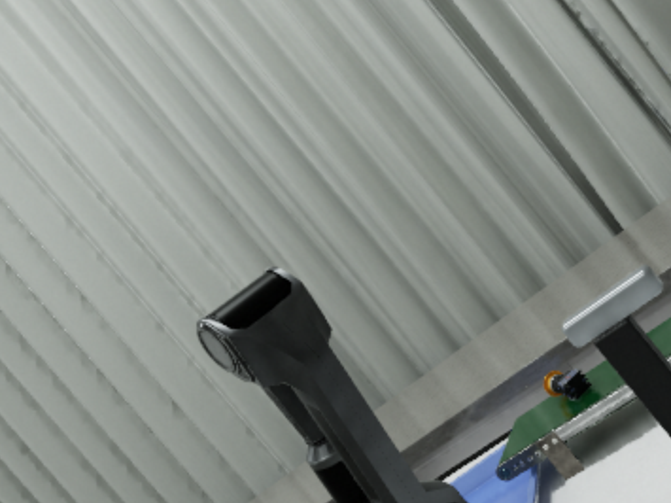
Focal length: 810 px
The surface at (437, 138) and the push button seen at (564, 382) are 1.04 m apart.
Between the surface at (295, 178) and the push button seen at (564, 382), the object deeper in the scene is the surface at (295, 178).
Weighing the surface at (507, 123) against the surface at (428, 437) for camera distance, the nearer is the surface at (428, 437).
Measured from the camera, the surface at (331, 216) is 2.15 m away.
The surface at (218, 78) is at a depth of 2.17 m.
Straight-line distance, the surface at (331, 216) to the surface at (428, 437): 0.82 m.
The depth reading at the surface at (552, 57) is 1.83 m.
